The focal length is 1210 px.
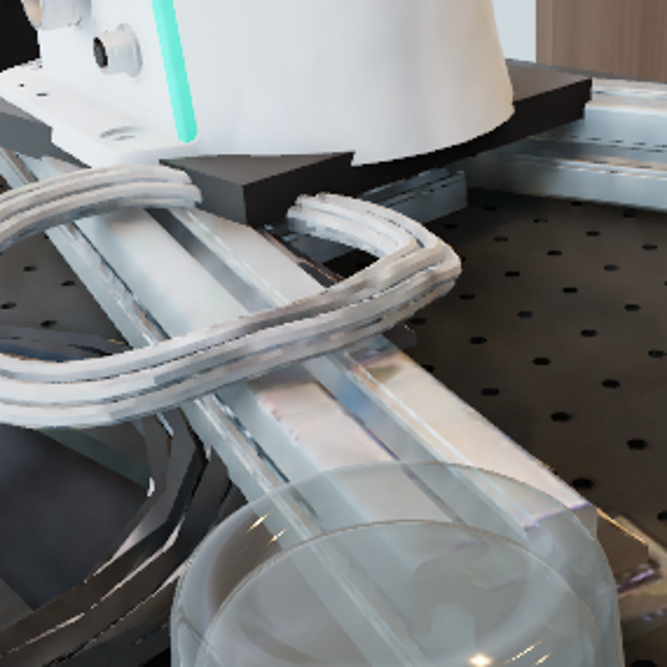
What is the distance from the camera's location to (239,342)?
272mm

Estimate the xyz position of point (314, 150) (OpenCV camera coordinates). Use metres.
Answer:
(-0.006, -0.059, 0.397)

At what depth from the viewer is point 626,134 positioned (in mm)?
466

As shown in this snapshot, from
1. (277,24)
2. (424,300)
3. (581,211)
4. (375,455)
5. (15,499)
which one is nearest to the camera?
(375,455)

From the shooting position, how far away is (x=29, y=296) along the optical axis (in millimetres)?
450

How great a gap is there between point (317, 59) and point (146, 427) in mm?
132

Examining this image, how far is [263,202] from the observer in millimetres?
378

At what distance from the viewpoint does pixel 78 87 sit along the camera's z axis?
1.583 feet

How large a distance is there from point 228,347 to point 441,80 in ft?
0.56

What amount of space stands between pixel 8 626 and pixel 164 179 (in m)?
0.17

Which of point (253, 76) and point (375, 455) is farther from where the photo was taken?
point (253, 76)

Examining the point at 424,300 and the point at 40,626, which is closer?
the point at 40,626

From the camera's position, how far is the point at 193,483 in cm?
31.5

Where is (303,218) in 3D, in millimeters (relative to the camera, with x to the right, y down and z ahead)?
(-9, -36, 383)

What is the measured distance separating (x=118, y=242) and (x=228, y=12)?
0.08 metres

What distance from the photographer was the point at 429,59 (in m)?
0.40

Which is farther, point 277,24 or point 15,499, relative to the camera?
point 277,24

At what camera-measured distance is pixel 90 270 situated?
42.9 centimetres

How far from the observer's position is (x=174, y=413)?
34.5 cm

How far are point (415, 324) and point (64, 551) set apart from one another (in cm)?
14.7

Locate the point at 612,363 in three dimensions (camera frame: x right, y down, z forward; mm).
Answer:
(85, 9, 365)

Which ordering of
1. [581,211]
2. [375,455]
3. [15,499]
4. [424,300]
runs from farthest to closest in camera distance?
[581,211] > [15,499] > [424,300] > [375,455]
